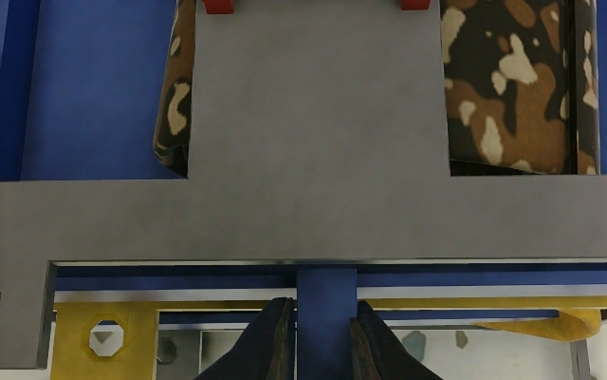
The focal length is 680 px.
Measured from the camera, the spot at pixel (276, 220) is 111 millimetres away.
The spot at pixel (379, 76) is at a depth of 117 millimetres.
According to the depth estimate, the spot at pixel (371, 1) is 122 millimetres from the camera.
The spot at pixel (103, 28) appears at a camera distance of 187 millimetres.
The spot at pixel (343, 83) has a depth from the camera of 117 millimetres.
